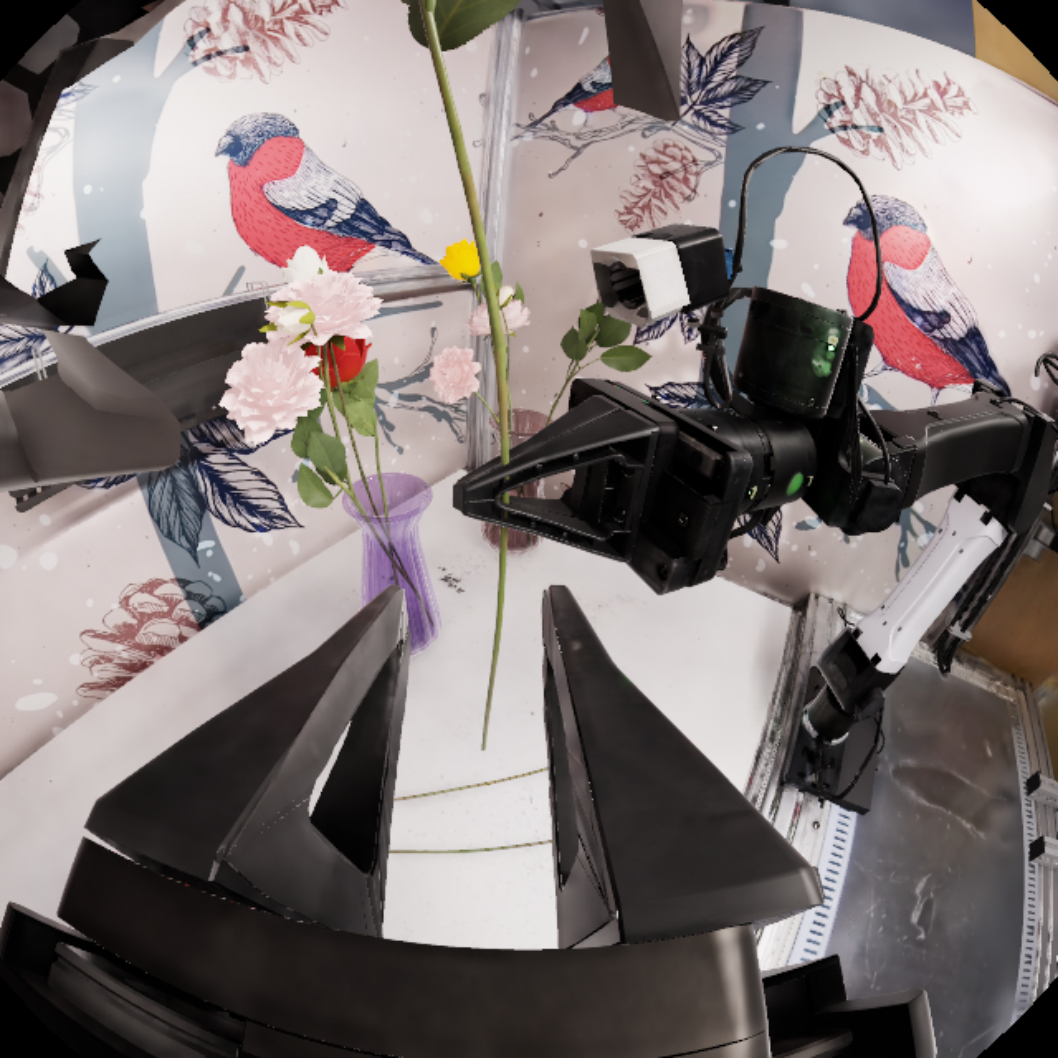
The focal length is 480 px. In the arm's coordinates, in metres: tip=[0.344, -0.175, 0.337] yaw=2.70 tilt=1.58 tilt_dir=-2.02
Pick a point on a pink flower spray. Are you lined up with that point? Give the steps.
Pink flower spray: at (311, 314)
Spot straight below the gripper: (478, 909)
Error right in the image ≈ -0.125 m
Error up in the image ≈ 0.209 m
Image right, in the arm's axes = (cos(yaw), sin(yaw)) = (cos(2.70), sin(2.70)) = (-0.904, 0.427)
Image up, in the arm's axes = (-sin(yaw), cos(yaw)) = (-0.427, -0.904)
Move = error right × image right + error up × image up = -0.125 × (-0.904, 0.427) + 0.209 × (-0.427, -0.904) = (0.024, -0.242) m
New position = tip + move = (0.344, -0.175) + (0.024, -0.242) = (0.368, -0.417) m
Distance to move = √(0.024² + (-0.242)²) = 0.243 m
Lined up (within 0.02 m)? 0.243 ≥ 0.02, so no
